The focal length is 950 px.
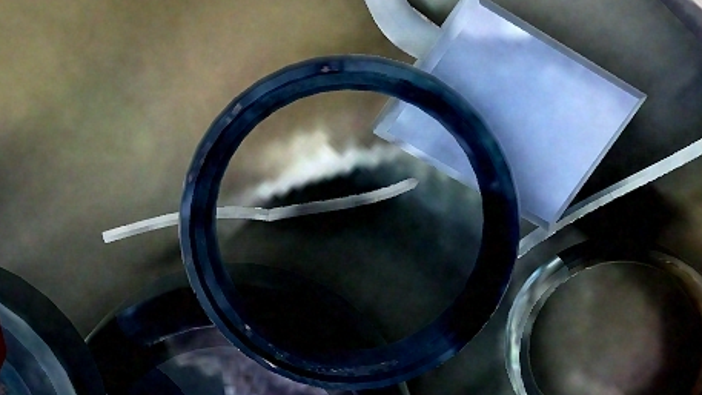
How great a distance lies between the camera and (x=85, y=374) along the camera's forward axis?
165 millimetres

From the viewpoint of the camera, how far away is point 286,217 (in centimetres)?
19.6

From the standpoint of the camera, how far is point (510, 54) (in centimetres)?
17.6

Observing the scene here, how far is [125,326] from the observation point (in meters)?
0.18

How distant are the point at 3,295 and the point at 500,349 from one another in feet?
0.35

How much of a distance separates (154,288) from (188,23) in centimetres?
5.5

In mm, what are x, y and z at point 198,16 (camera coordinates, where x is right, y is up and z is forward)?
(-32, 38, 197)

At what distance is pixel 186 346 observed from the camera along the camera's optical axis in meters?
0.19

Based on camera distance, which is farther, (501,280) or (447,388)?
(447,388)

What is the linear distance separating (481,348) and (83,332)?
88 mm

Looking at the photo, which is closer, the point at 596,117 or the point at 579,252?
the point at 596,117

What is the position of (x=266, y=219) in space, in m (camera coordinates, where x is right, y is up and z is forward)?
(-0.018, -0.004, 0.196)

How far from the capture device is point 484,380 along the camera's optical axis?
8.33 inches

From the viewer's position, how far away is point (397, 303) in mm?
208

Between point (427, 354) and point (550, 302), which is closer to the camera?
point (427, 354)

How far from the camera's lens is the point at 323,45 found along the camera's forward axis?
0.20 m

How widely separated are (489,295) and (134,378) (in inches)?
2.89
